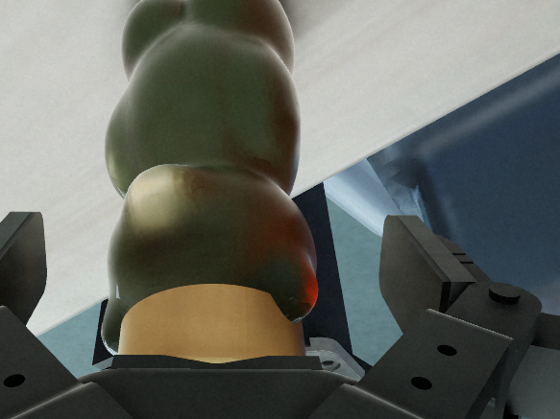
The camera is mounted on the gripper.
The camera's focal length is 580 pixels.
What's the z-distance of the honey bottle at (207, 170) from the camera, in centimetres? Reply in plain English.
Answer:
The estimated depth of the honey bottle at (207, 170) from the camera is 13.2 cm.
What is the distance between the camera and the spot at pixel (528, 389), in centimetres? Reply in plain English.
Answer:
Measured from the camera, the spot at pixel (528, 389) is 10.8 cm away.
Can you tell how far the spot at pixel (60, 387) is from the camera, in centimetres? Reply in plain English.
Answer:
Along the camera's viewing axis, the spot at pixel (60, 387) is 7.0 cm out.
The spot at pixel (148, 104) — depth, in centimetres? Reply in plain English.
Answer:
From the lens, the spot at pixel (148, 104) is about 15.0 cm away.
